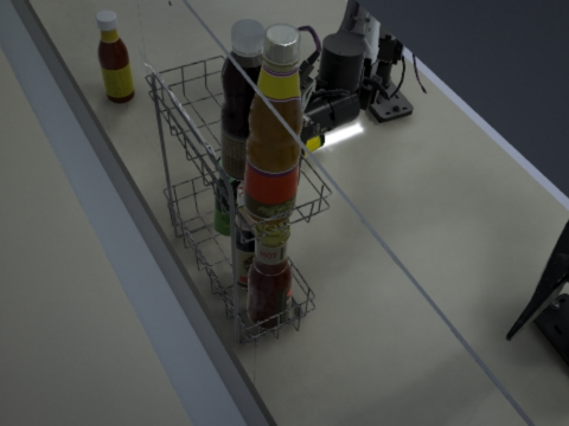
how much further is the chili sauce bottle seen at (x=113, y=68) than the spot at pixel (x=238, y=194) from the cam

32.5 cm

how much further is the spot at pixel (x=384, y=83) than the grey wire rack seen at (x=229, y=188) from the cam

56.5 cm

how much further is the spot at pixel (x=283, y=256) than the spot at pixel (x=296, y=88) from the cam

19.8 cm

